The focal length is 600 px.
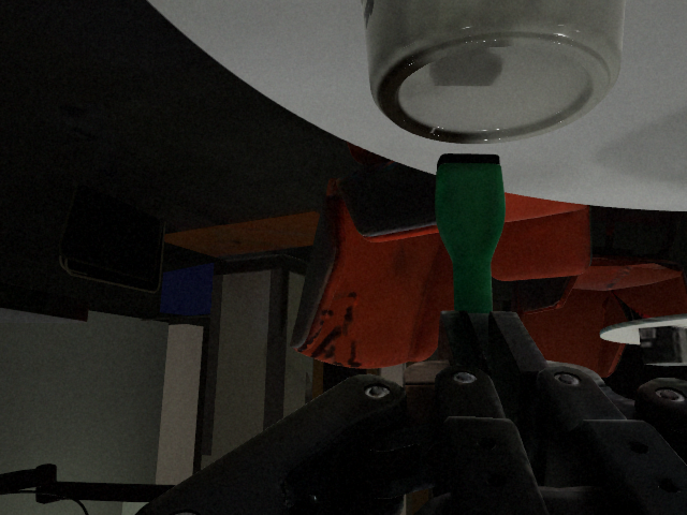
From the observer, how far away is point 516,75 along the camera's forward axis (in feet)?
0.59

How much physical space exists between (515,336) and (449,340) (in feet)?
0.06

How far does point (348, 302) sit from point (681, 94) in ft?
4.04

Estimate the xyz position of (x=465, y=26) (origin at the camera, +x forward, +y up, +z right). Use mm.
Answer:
(157, 60, 32)

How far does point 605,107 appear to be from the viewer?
0.38 m

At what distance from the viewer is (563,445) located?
0.358 ft

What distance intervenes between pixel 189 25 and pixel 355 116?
0.431ft

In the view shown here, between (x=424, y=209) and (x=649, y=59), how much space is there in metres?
0.88

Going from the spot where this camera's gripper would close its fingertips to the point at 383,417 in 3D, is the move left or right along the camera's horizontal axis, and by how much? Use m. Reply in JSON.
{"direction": "left", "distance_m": 0.029}

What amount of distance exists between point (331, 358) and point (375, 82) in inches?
55.36

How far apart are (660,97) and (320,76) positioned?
0.677 feet

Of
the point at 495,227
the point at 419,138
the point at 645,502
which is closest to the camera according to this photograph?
the point at 645,502

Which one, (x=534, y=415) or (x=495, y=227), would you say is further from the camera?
(x=495, y=227)

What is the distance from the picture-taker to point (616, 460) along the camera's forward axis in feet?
0.30

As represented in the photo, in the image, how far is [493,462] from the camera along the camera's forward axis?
0.09m

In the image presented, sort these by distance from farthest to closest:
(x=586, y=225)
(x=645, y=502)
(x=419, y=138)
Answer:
1. (x=586, y=225)
2. (x=419, y=138)
3. (x=645, y=502)

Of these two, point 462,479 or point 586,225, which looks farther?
point 586,225

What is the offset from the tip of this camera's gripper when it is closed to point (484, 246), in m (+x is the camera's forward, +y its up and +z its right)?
(0.002, 0.027, 0.003)

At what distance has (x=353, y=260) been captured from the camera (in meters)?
1.55

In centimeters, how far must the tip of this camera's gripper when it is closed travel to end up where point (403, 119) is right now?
8.0

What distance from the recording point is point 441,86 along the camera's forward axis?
0.19m

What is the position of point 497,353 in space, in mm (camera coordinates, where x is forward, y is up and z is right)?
(155, -25, 40)

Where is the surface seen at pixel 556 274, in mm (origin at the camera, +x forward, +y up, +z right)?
(1566, -43, 553)

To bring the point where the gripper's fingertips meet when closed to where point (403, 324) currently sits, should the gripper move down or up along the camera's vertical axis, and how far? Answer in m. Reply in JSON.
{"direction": "down", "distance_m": 0.167}

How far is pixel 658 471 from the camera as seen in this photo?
88mm

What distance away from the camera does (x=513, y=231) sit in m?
1.62
